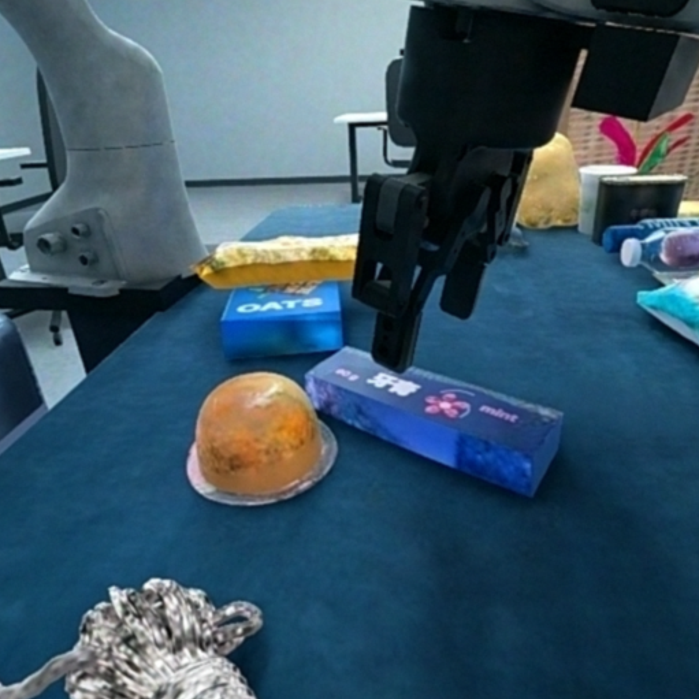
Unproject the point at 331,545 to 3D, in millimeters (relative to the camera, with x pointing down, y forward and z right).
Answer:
(96, 258, -9)

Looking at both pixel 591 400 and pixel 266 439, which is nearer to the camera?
pixel 266 439

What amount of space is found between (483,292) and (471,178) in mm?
326

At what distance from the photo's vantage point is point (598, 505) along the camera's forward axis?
271 mm

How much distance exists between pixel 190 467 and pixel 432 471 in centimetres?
14.4

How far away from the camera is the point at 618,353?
0.414 m

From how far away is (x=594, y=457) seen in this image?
30.4 centimetres

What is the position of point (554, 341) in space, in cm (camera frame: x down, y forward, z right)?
(-0.8, 44.0, 17.6)

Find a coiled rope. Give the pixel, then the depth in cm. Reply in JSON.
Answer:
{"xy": [156, 673], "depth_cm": 17.4}

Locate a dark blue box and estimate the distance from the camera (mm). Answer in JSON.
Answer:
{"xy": [345, 385], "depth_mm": 339}

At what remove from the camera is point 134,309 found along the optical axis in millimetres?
551

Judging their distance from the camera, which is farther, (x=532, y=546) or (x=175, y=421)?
(x=175, y=421)

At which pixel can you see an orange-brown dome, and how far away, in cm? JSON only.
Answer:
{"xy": [240, 437], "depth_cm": 28.1}

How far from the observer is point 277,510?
0.280 m

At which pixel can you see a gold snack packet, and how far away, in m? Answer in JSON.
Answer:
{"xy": [220, 266], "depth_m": 0.479}

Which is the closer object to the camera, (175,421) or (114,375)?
(175,421)

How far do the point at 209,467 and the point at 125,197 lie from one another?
35.8cm

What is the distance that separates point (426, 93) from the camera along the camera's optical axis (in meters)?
0.211

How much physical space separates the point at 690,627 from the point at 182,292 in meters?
0.524

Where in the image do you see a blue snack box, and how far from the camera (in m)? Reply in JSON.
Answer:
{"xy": [257, 316], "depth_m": 0.426}

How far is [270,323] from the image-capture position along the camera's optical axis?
428 millimetres

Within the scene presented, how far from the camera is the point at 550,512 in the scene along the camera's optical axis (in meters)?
0.268
